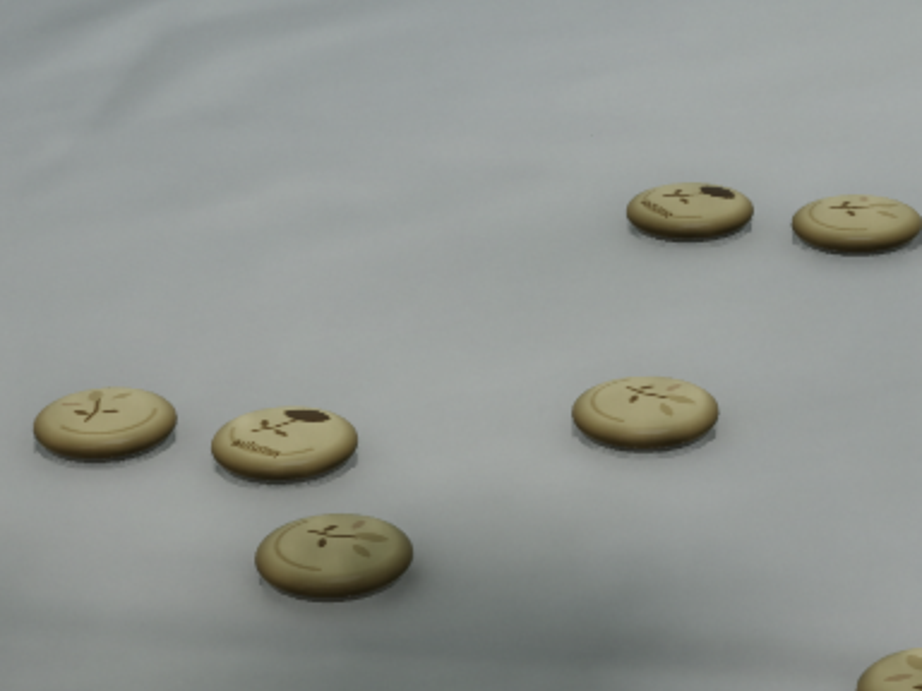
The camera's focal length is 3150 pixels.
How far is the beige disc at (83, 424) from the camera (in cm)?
55.5
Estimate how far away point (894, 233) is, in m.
0.602
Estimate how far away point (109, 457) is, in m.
0.536
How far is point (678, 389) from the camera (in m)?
0.540
